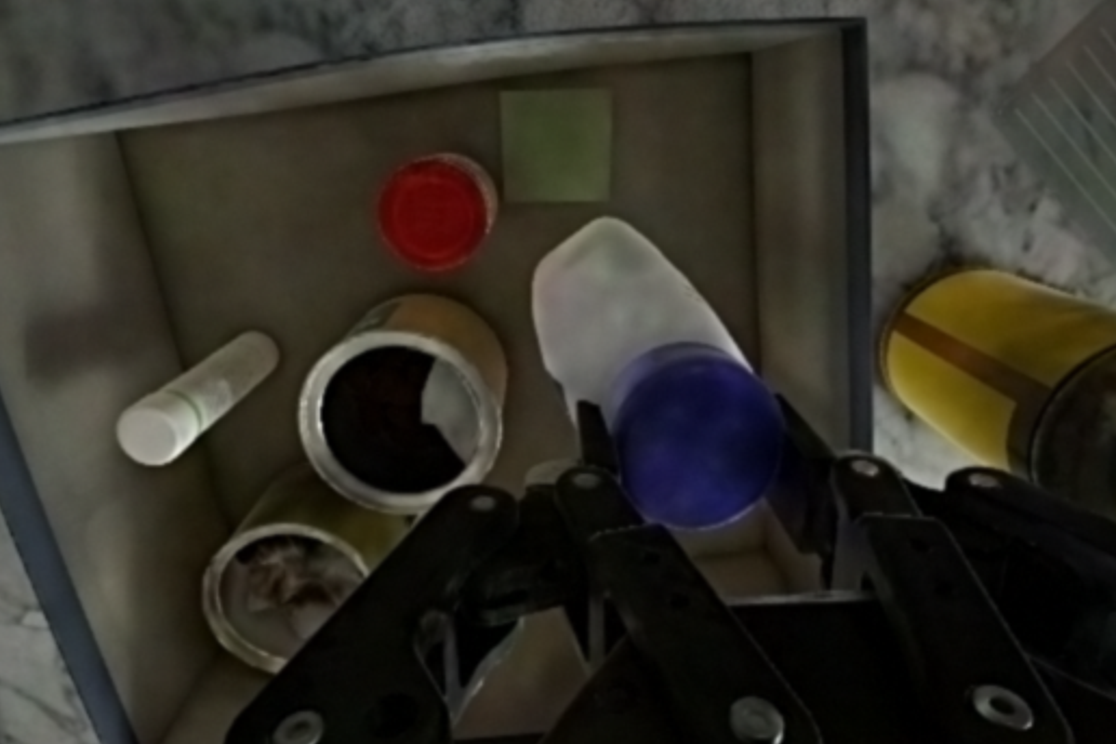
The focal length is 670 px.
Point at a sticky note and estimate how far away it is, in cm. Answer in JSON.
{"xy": [546, 141], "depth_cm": 31.4}
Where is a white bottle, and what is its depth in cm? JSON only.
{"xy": [589, 310], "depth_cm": 17.1}
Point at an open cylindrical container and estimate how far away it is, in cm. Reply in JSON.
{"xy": [373, 431], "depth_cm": 33.4}
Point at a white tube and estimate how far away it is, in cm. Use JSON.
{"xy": [249, 349], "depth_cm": 31.9}
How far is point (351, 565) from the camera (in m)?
0.34
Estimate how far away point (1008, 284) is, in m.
0.30
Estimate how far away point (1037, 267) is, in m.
0.34
